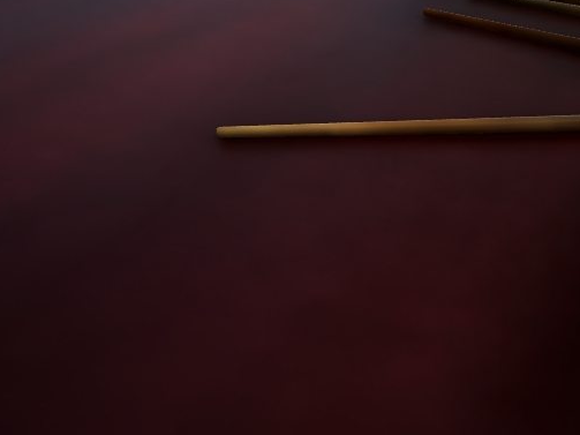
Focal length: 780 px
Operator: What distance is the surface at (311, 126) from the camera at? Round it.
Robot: 0.32 metres.
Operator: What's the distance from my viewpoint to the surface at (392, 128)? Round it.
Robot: 0.32 metres.
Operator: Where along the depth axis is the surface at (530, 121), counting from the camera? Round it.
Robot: 0.32 metres.
